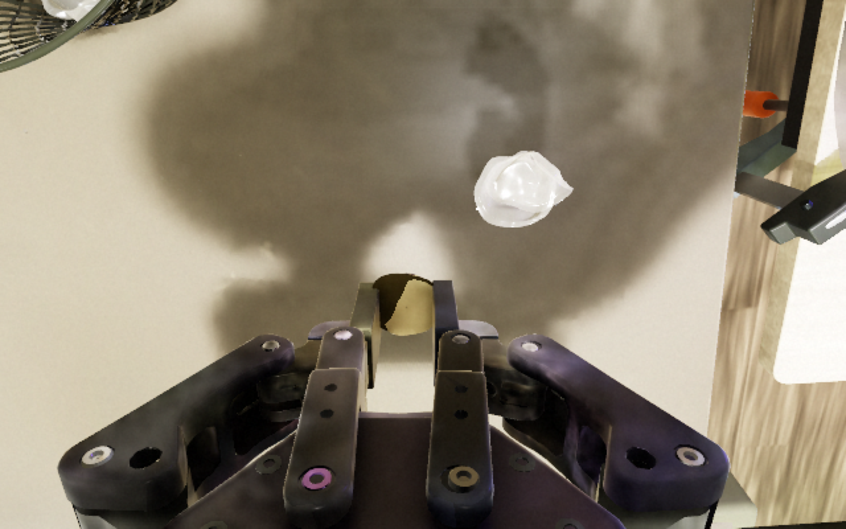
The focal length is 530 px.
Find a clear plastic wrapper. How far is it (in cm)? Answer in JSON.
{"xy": [520, 203], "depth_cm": 25.9}
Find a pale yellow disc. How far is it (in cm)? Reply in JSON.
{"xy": [413, 294], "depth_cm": 18.6}
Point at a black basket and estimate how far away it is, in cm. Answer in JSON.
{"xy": [116, 15], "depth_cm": 21.4}
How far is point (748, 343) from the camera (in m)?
1.386
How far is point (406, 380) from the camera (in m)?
0.344
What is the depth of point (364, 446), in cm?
11.0
